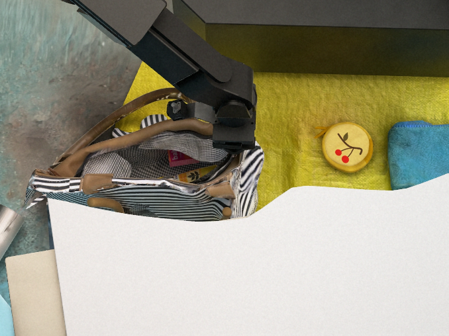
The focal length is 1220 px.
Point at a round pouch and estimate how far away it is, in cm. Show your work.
Location: (340, 139)
Endpoints: (339, 122), (348, 172)
Size in the image = √((348 - 339)² + (172 - 122)²) = 51 px
Actual size ≈ 9.8 cm
Distance = focal length · actual size / size in the image = 1220 · 9.8 / 51 = 234.4 cm
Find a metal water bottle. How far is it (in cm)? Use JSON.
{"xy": [1, 223], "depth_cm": 216.0}
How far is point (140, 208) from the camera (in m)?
2.07
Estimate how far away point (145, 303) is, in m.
1.36
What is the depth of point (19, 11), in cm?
237.3
